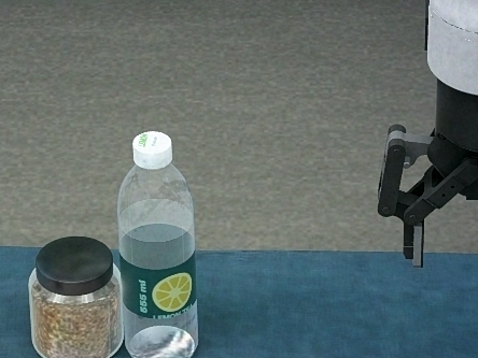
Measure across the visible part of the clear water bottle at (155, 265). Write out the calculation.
True size ≈ 6.2 cm
Opposite edges: (120, 267), (195, 264)
Size in the image = √((195 - 120)² + (267 - 264)²) = 75 px
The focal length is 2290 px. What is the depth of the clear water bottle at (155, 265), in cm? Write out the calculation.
Depth = focal length · true size / size in the image = 2290 · 6.2 / 75 = 189.3 cm
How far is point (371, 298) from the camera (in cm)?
202.5
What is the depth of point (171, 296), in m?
1.91
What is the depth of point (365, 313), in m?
2.01
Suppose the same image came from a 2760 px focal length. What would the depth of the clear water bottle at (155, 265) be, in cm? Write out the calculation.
Depth = focal length · true size / size in the image = 2760 · 6.2 / 75 = 228.2 cm
